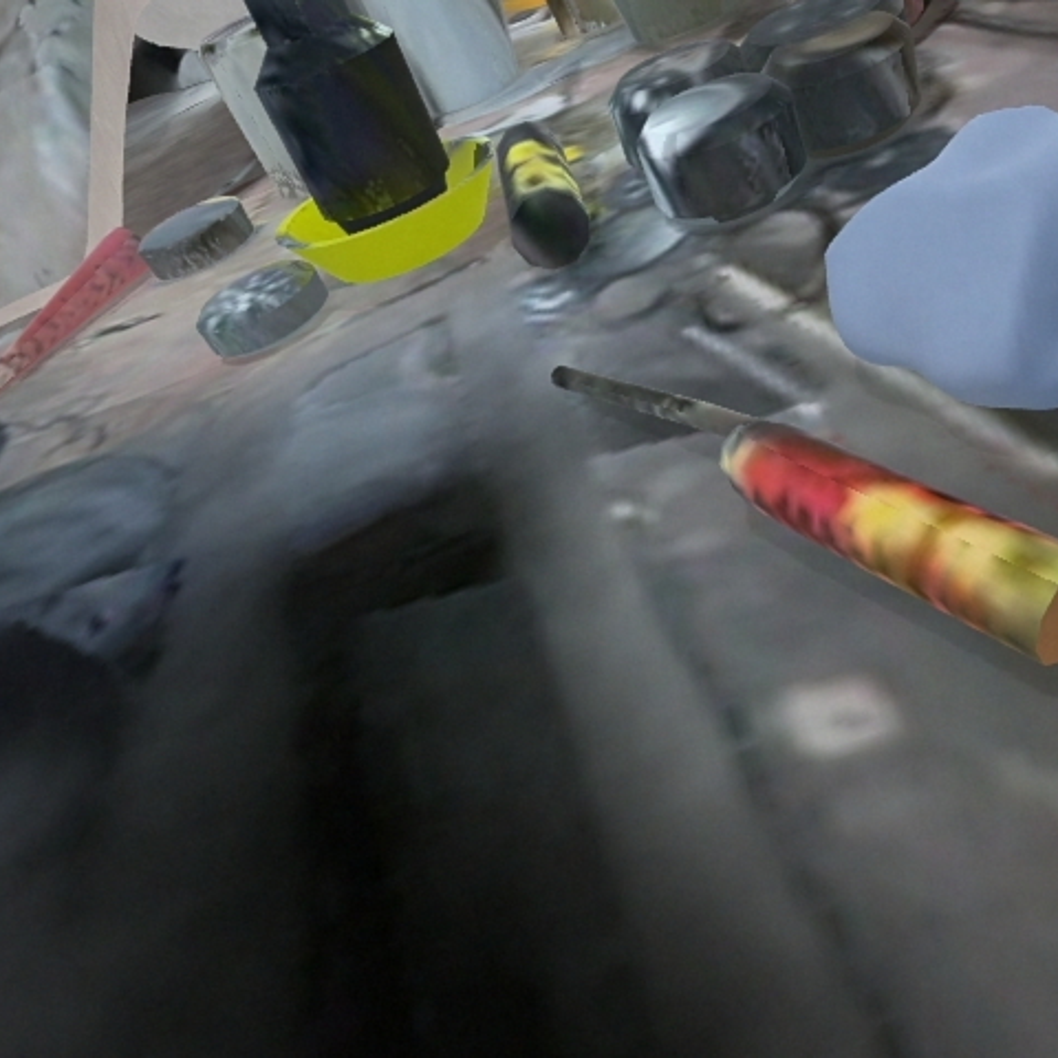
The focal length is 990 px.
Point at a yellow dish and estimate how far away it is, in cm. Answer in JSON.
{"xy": [364, 250], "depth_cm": 34.8}
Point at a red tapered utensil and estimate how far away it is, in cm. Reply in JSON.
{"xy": [111, 254], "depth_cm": 46.9}
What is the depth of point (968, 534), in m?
0.153
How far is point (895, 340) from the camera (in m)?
0.201
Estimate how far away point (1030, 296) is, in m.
0.179
